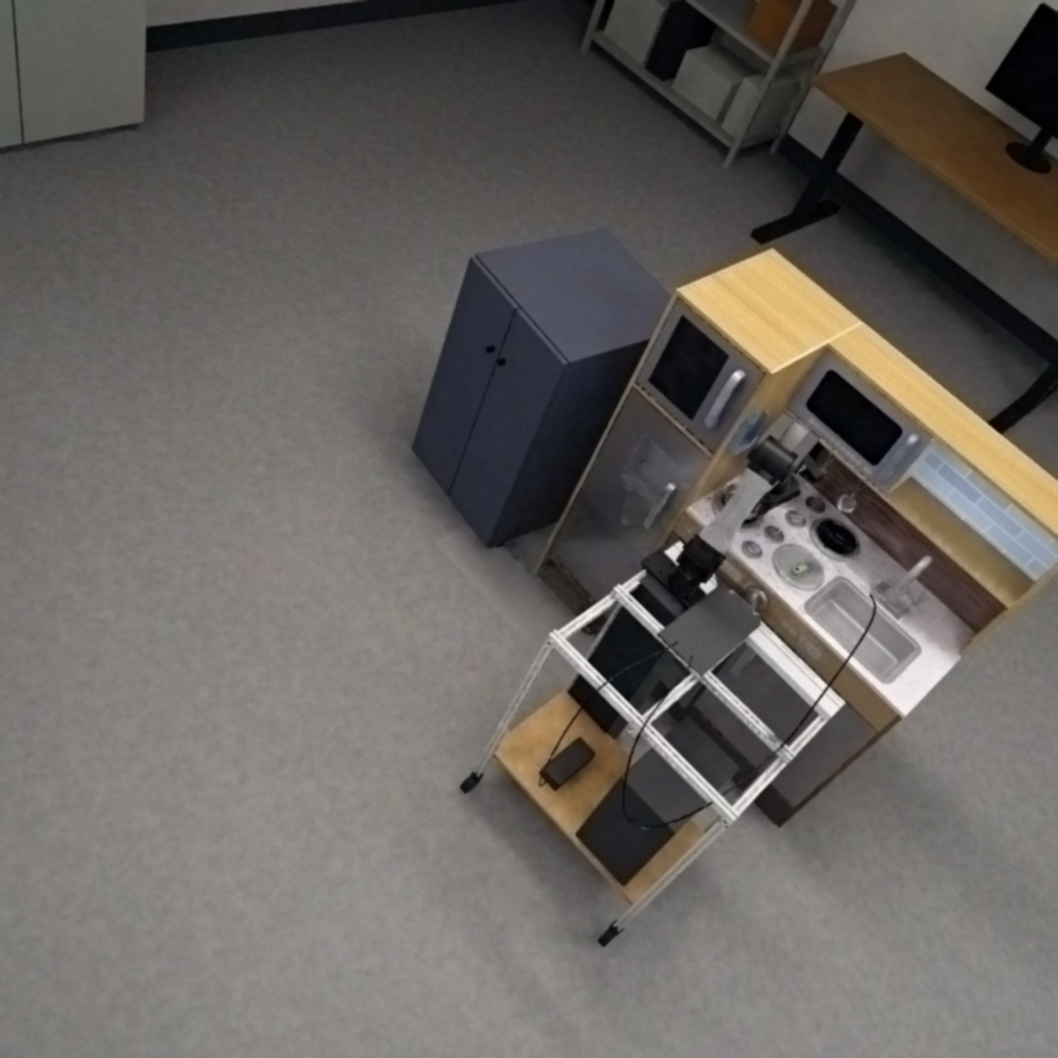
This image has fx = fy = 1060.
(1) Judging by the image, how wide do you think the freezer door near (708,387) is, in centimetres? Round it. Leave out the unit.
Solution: 26
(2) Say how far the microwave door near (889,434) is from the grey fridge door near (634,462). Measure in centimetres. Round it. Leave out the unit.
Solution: 63
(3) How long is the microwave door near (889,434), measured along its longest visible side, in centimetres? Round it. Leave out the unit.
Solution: 31
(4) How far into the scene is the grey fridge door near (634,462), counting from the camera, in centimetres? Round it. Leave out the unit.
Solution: 269
